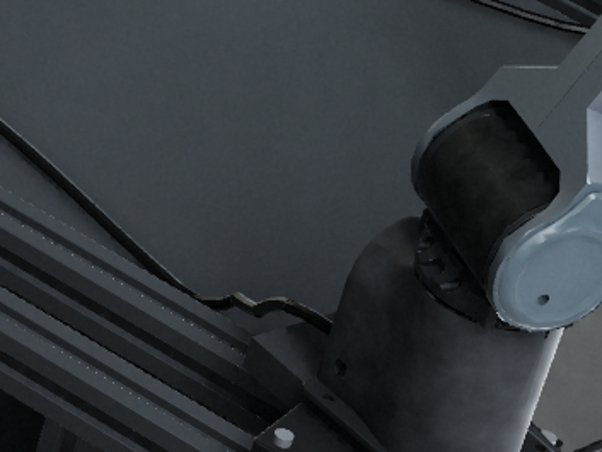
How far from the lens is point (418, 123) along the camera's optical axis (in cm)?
192.4

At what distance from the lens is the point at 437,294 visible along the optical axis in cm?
149.1

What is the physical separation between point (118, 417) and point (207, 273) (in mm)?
169

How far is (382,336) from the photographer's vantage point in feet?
5.018

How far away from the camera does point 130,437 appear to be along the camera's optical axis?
5.222ft

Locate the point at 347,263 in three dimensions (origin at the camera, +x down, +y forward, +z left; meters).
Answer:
(0.019, 1.781, -0.024)

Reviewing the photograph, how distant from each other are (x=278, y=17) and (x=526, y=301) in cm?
55.1

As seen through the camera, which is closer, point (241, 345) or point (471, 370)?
point (471, 370)

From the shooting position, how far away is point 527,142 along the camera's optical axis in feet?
4.886

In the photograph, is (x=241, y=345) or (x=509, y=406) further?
(x=241, y=345)

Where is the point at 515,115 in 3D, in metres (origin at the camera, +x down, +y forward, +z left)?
(-0.048, 1.507, -0.093)

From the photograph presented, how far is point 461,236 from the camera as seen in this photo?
1480 millimetres

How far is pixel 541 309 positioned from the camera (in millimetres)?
1470

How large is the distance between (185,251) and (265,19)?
26.5 centimetres

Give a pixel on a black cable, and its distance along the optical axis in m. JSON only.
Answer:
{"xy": [34, 157], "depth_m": 1.771}

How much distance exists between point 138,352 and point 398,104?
0.332 metres

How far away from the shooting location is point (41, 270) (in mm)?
1672
